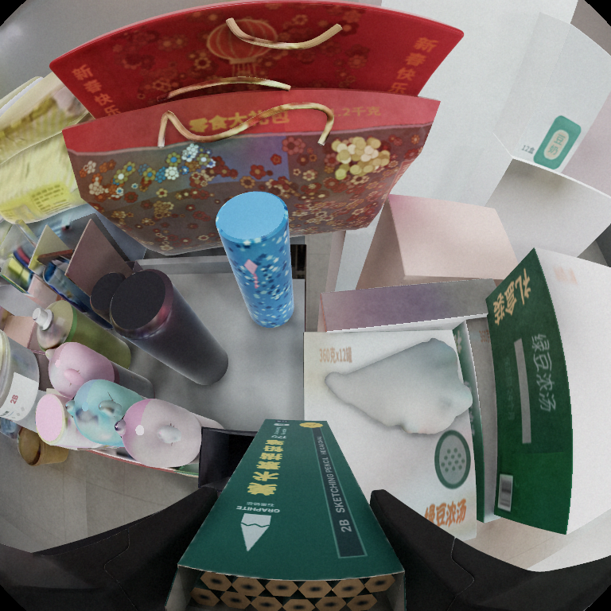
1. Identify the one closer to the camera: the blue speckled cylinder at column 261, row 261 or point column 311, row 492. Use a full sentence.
Of point column 311, row 492 and the blue speckled cylinder at column 261, row 261, the one nearer the lens is point column 311, row 492.
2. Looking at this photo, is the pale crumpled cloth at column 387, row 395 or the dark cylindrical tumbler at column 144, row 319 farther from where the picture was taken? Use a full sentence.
Out of the pale crumpled cloth at column 387, row 395 and the dark cylindrical tumbler at column 144, row 319, the one further from the camera is the pale crumpled cloth.
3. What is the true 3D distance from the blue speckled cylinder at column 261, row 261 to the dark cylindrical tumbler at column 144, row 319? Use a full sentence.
The estimated distance from the dark cylindrical tumbler at column 144, row 319 to the blue speckled cylinder at column 261, row 261 is 11.2cm.
